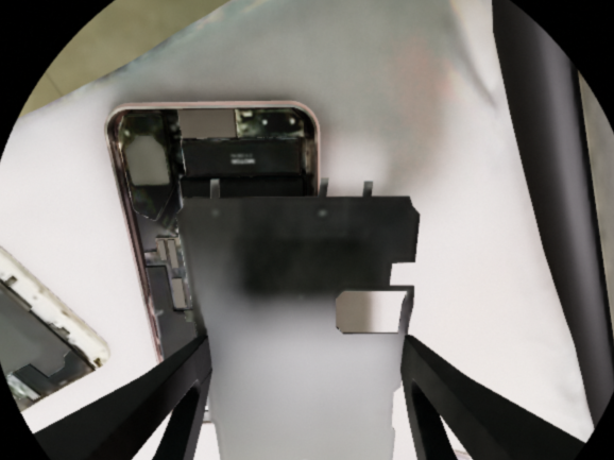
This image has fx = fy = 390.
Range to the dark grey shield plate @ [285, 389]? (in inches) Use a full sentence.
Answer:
The camera sees the dark grey shield plate @ [285, 389] at a depth of 5.3 inches.
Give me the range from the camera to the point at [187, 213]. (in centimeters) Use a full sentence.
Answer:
The estimated depth of the point at [187, 213] from the camera is 10.9 centimeters.
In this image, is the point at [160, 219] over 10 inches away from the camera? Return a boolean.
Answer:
False
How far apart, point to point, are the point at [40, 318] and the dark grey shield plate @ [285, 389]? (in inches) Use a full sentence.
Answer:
The direct distance between the point at [40, 318] and the dark grey shield plate @ [285, 389] works out to 4.9 inches.
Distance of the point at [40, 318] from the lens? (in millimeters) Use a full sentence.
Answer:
From the viewpoint of this photo, the point at [40, 318] is 180 millimeters away.
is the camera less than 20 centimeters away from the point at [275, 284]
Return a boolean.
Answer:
True
